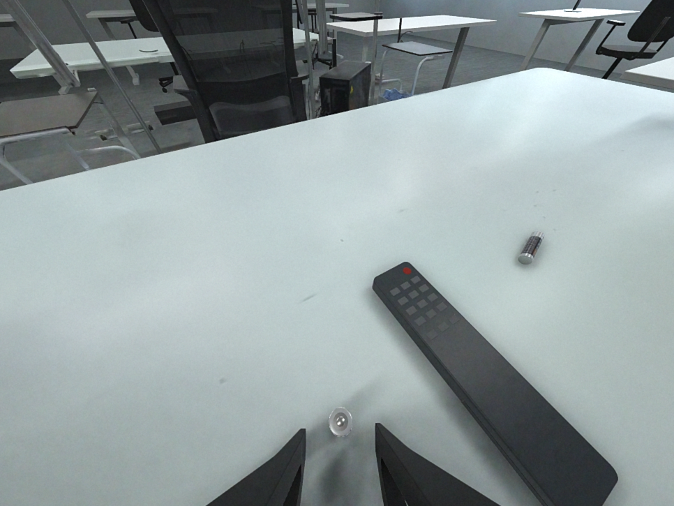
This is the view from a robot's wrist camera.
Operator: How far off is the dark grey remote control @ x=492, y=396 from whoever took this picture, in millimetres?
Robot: Approximately 122 millimetres.
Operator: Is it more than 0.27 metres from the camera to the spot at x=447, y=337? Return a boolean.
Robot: false
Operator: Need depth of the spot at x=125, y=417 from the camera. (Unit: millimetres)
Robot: 128 millimetres.
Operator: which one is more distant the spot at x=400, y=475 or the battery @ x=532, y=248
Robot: The battery @ x=532, y=248, I'd say.
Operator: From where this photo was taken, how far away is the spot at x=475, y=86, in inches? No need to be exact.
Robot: Approximately 21 inches.
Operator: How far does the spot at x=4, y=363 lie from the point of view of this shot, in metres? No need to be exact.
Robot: It's 0.15 metres away.
